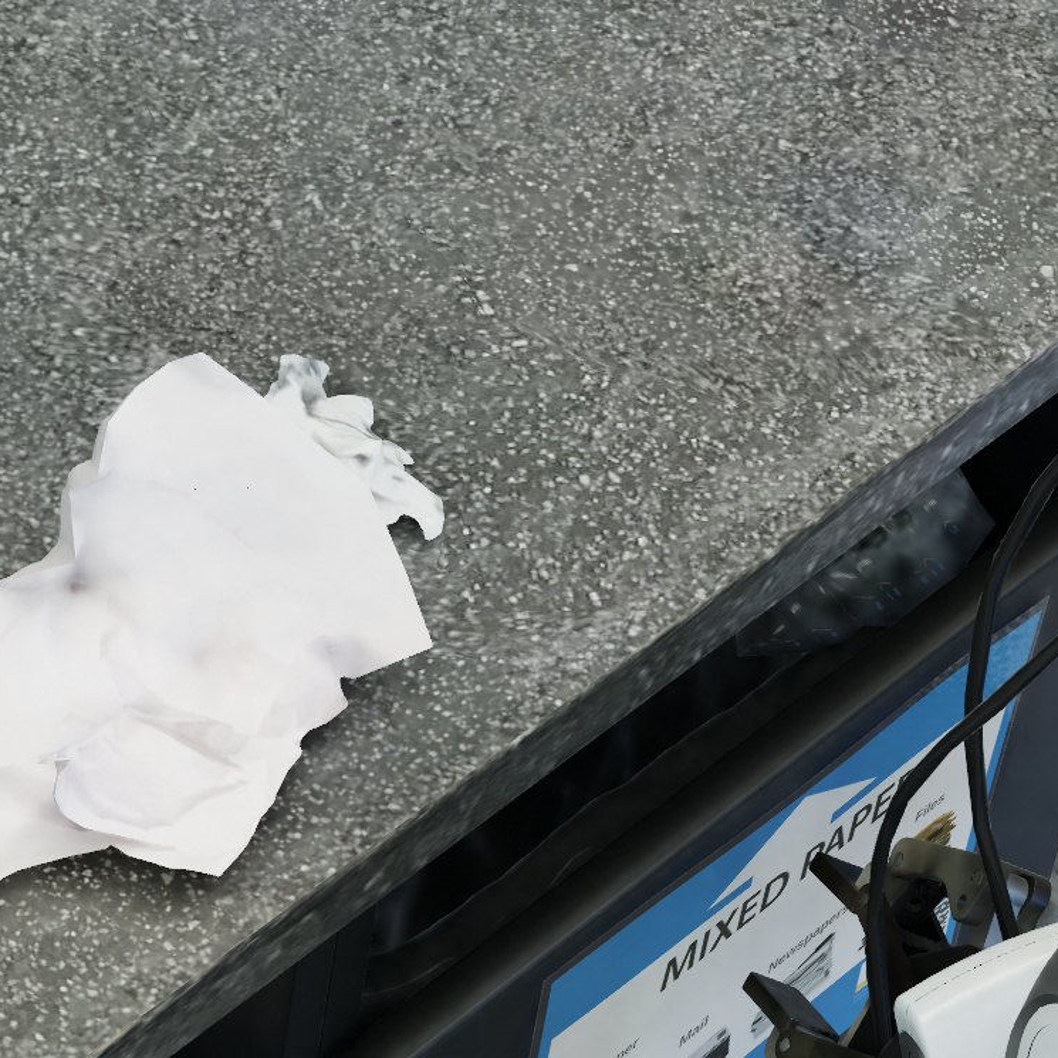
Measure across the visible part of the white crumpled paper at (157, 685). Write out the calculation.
Physical size ≈ 10.8 cm
Endpoints: (27, 565), (275, 794)
Size in the image = √((275 - 27)² + (794 - 565)²) = 338 px
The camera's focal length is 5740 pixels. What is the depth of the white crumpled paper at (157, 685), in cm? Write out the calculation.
Depth = focal length · physical size / size in the image = 5740 · 10.8 / 338 = 183.4 cm
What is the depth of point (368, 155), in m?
2.06
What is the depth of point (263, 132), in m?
2.06
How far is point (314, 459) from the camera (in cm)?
184.3
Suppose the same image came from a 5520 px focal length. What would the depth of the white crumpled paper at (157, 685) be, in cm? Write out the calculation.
Depth = focal length · physical size / size in the image = 5520 · 10.8 / 338 = 176.4 cm
